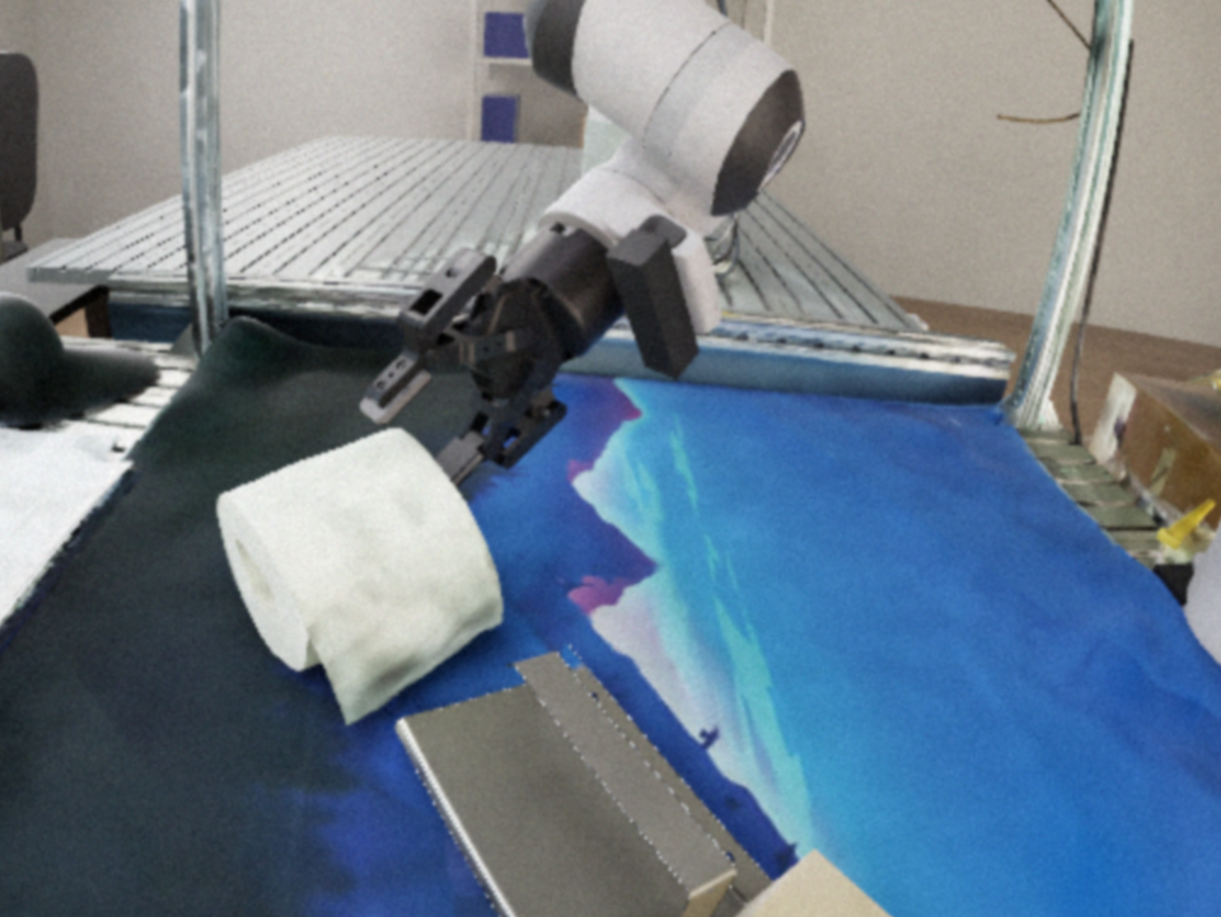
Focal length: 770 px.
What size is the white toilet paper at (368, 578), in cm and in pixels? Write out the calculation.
Physical span ≈ 12.9 cm
Endpoints: (308, 459), (418, 678)
Span in pixels = √((418 − 308)² + (678 − 459)²) = 245 px
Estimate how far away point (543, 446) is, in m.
0.617
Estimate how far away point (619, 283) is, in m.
0.419
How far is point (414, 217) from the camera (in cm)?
102.8
